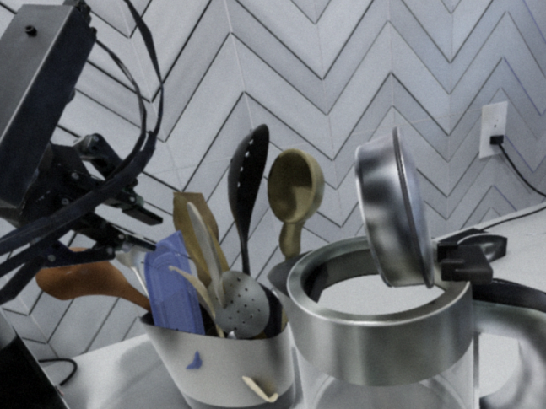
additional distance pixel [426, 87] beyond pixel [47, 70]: 433 mm
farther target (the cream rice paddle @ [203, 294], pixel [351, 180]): Pixel [351, 180]
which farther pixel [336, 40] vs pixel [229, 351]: Pixel [336, 40]
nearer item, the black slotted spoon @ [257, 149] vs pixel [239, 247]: The black slotted spoon @ [257, 149]
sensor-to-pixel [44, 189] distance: 285 mm
